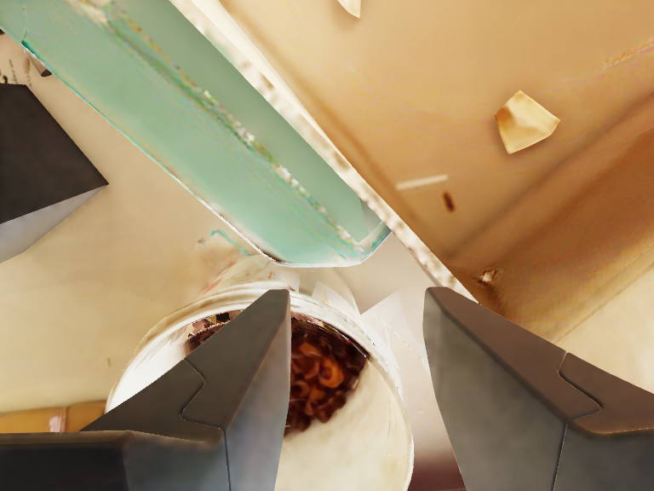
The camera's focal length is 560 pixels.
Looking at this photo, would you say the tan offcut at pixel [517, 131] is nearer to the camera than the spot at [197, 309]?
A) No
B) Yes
B
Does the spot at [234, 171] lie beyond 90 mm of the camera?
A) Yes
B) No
A
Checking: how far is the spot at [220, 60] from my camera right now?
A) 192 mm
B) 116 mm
A
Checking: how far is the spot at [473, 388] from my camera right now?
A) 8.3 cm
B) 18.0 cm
A
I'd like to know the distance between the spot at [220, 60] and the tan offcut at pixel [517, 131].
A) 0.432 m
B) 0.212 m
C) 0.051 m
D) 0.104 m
D
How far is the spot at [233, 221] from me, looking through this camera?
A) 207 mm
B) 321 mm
A
